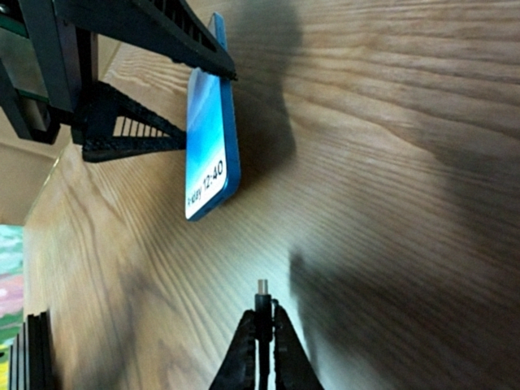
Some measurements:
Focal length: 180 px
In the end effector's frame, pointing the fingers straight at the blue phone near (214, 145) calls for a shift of 0.030 meters left and 0.077 meters up.
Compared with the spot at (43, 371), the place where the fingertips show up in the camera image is higher.
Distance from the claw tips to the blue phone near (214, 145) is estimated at 0.097 meters.
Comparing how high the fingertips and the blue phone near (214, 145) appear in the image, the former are lower.
